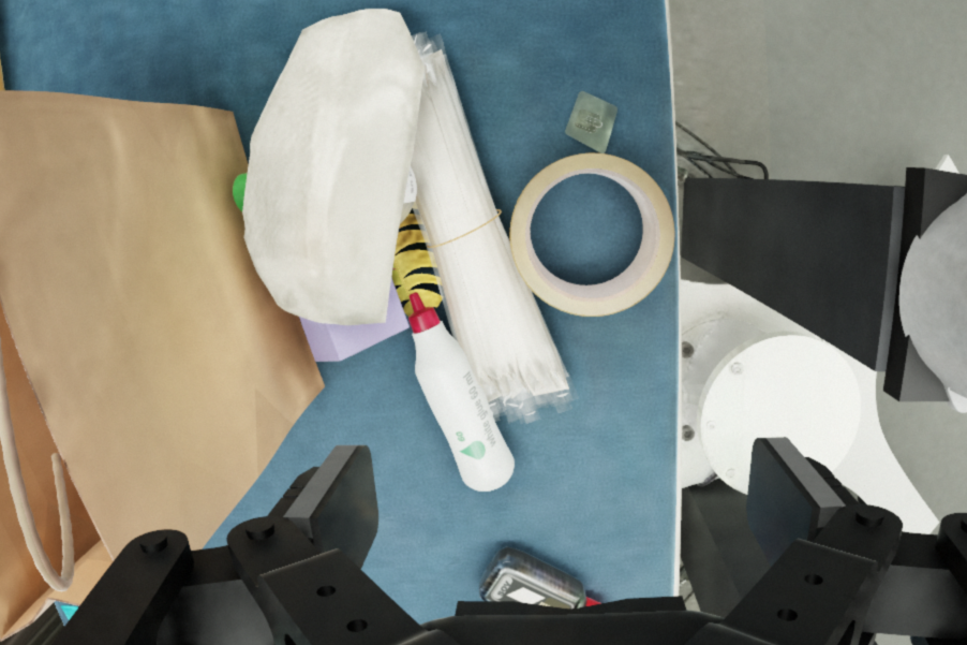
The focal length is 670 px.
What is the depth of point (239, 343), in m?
0.343
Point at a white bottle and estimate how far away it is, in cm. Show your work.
Location: (464, 418)
Edges: (426, 330), (496, 488)
Span in the image = √((496 − 426)² + (488 − 330)²) = 173 px
True span ≈ 11.4 cm
Depth = focal length × true span ÷ span in the image = 670 × 11.4 ÷ 173 = 44.2 cm
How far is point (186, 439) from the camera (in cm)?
27.3
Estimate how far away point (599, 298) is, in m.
0.398
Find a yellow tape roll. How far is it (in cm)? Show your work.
Location: (650, 250)
Edges: (510, 235), (674, 235)
Span in the image = 674 − 510 = 164 px
True span ≈ 9.6 cm
Depth = focal length × true span ÷ span in the image = 670 × 9.6 ÷ 164 = 39.2 cm
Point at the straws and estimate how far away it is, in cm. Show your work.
Location: (497, 318)
Edges: (426, 247), (500, 219)
Span in the image = √((500 − 426)² + (247 − 219)²) = 79 px
True span ≈ 4.9 cm
Depth = focal length × true span ÷ span in the image = 670 × 4.9 ÷ 79 = 41.6 cm
